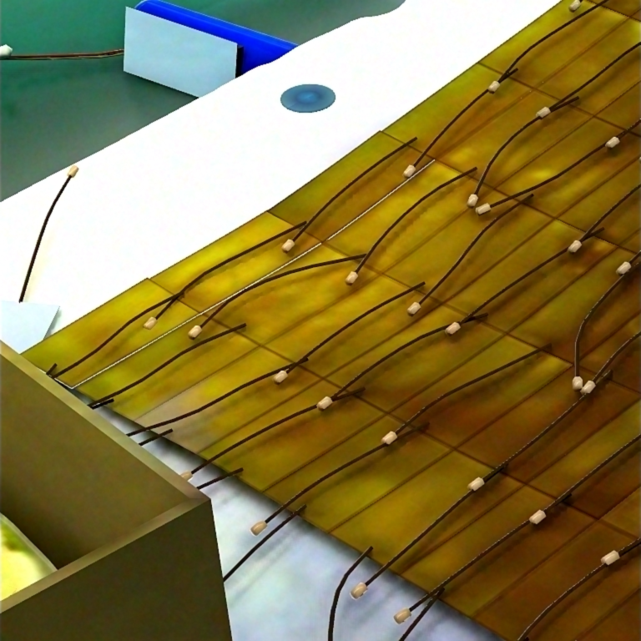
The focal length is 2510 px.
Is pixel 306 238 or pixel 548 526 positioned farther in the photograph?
pixel 306 238

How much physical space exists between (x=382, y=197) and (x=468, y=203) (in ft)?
0.09

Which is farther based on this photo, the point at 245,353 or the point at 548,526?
the point at 245,353

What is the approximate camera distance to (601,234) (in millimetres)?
703

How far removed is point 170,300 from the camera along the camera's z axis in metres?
0.69

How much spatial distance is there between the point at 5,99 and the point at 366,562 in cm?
29.0

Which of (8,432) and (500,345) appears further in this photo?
(500,345)

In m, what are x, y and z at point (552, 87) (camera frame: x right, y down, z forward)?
(0.070, -0.071, 0.759)

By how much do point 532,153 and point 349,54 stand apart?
9.4cm

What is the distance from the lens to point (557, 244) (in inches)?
27.62

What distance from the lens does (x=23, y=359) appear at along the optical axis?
547 mm

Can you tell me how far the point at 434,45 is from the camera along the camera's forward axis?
806 mm

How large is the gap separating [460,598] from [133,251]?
7.08 inches

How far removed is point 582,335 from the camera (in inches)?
26.34

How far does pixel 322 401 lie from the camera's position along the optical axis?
2.115 ft

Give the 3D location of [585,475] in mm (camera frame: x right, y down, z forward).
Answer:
(65, 38, 620)

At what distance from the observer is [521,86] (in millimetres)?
761
